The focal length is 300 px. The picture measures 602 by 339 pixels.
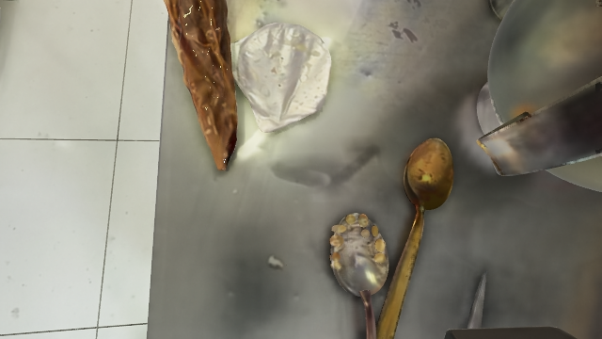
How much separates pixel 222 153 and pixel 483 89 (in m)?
0.26

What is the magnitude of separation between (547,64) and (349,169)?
0.487 feet

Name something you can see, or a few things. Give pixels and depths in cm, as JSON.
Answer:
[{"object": "gold spoon", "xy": [427, 182], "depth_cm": 27.3}, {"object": "crumpled whitish wrapper", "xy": [293, 86], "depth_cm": 26.5}, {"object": "steel spoon", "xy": [365, 272], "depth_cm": 24.2}]

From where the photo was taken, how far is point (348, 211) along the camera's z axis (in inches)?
10.08

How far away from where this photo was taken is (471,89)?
308 millimetres

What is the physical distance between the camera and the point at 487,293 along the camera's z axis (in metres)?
0.26

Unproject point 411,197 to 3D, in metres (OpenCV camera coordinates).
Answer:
(0.097, 0.024, 0.265)

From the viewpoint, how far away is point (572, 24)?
0.526 feet

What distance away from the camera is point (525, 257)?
0.27 meters

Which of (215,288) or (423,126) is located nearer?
(215,288)

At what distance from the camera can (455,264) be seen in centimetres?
26.1

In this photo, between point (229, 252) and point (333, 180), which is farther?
point (333, 180)

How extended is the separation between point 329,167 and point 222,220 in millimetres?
100

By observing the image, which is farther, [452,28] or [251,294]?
[452,28]

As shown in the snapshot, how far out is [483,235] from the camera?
272 mm

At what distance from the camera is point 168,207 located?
0.23 m

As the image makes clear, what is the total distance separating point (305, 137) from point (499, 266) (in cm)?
20.7

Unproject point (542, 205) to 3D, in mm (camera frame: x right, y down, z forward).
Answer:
(232, 35, 290)
